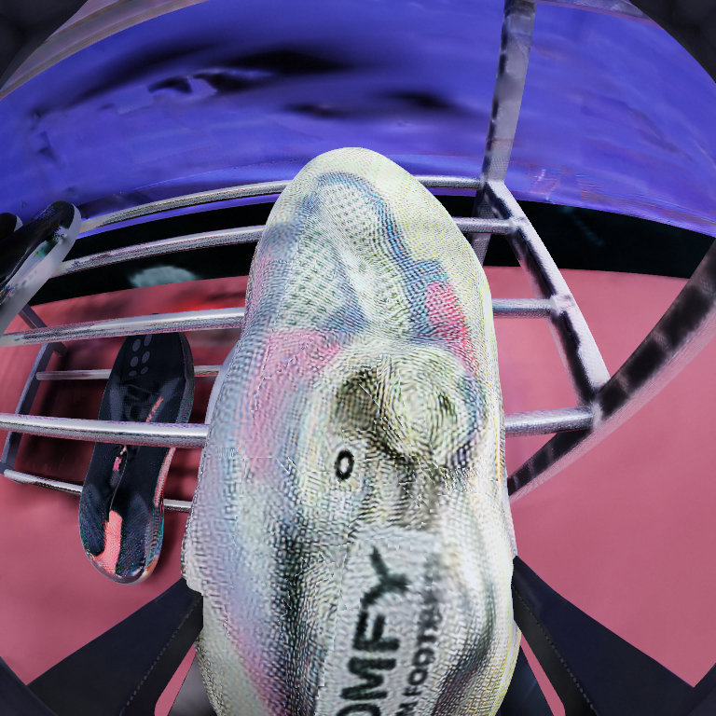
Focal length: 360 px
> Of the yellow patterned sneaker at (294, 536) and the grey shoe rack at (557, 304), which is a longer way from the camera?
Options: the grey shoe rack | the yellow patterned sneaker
the grey shoe rack
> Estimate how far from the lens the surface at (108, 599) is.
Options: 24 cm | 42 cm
24 cm
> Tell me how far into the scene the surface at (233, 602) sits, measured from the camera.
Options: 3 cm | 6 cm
6 cm
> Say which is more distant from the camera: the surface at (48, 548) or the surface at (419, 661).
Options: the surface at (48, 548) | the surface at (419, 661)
the surface at (48, 548)
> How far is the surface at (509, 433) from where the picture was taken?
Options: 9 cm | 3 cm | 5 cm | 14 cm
14 cm
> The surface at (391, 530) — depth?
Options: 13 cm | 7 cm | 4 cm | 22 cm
7 cm
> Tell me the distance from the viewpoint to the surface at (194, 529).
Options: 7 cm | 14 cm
7 cm
